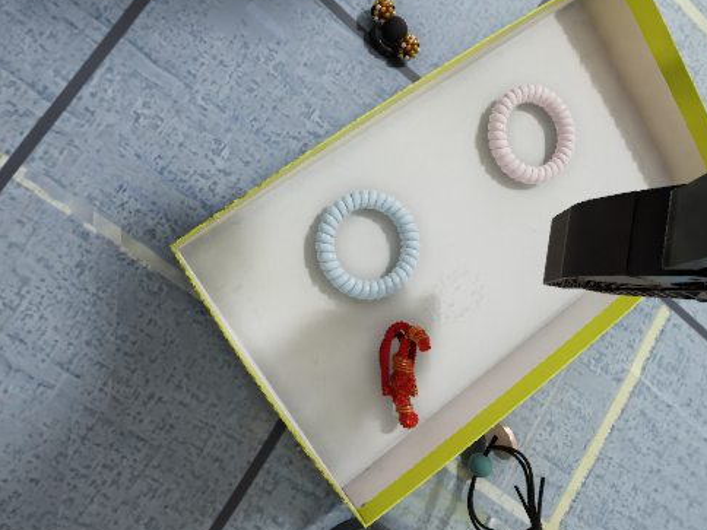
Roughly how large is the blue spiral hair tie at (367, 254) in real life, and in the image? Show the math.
Real size ≈ 5.4 cm
Opposite edges: (367, 191), (367, 298)
Size in pixels = 298 - 191 = 107 px
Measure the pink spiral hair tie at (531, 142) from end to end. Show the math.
Real size ≈ 5.4 cm
Opposite edges: (531, 85), (531, 183)
Size in pixels = 183 - 85 = 98 px
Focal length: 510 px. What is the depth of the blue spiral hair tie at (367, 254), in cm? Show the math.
Depth = focal length · real size / size in pixels = 510 · 5.4 / 107 = 25.7 cm
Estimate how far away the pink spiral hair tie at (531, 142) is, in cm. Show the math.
Depth = focal length · real size / size in pixels = 510 · 5.4 / 98 = 28.1 cm
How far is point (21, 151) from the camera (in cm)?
22.6
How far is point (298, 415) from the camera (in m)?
0.259
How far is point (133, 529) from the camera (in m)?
0.239
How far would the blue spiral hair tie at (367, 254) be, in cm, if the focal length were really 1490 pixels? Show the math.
Depth = focal length · real size / size in pixels = 1490 · 5.4 / 107 = 75.2 cm
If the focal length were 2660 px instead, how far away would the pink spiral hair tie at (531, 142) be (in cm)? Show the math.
Depth = focal length · real size / size in pixels = 2660 · 5.4 / 98 = 146.6 cm
